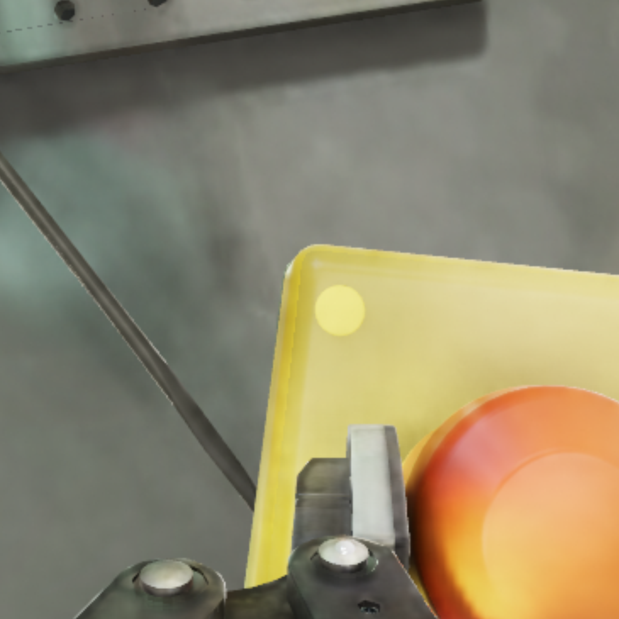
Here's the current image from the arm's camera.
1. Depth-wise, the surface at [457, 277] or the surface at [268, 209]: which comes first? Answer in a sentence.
The surface at [457, 277] sits closer.
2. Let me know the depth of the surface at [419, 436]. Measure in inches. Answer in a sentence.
It's 7.2 inches away.
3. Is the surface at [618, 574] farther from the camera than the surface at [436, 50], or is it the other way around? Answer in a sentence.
The surface at [436, 50] lies farther out.
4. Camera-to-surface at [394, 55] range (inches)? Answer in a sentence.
Its depth is about 12.7 inches.
